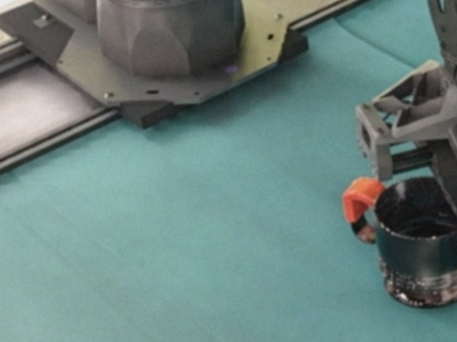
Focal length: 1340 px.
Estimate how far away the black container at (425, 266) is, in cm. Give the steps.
True size ≈ 9.3 cm
Opposite edges: (409, 177), (413, 307)
Size in pixels = √((413 - 409)² + (307 - 177)²) = 130 px
Distance from the camera = focal length · true size / size in pixels = 1340 · 9.3 / 130 = 95.9 cm
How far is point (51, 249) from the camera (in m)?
1.04
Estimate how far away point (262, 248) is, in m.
1.02
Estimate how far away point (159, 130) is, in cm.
117.2
